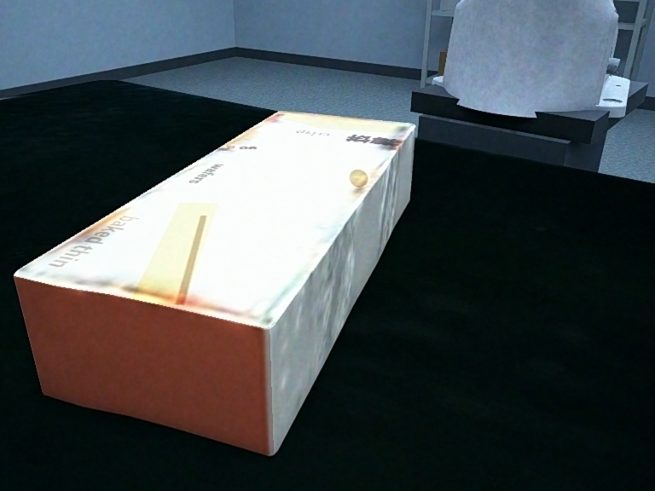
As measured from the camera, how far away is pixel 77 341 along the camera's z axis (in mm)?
190

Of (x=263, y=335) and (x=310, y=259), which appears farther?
(x=310, y=259)

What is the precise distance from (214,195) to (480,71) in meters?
0.362

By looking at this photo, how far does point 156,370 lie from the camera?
0.608ft

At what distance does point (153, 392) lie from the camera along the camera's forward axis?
190 millimetres

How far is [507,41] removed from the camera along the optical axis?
0.510 meters

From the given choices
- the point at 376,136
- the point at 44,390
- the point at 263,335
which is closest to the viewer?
the point at 263,335

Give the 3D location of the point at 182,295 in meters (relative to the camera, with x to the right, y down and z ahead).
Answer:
(-0.043, 0.015, 0.177)

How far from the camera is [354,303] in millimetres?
263

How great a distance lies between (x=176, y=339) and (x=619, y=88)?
0.563 m

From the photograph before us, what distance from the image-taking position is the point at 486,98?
52.9 cm

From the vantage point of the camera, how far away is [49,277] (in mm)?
186

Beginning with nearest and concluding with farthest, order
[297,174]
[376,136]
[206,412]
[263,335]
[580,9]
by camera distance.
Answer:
[263,335] < [206,412] < [297,174] < [376,136] < [580,9]

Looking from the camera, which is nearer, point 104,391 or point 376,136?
point 104,391

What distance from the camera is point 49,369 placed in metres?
0.201

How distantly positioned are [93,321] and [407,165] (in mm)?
211

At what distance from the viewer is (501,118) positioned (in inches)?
21.04

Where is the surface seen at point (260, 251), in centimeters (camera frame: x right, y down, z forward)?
(-2.3, 0.2, 20.3)

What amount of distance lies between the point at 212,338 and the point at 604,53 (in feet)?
1.533

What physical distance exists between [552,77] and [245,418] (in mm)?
437

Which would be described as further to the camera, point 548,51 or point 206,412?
point 548,51

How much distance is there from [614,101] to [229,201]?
442 millimetres

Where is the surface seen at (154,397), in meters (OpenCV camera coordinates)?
(-0.055, 0.048, 0.191)
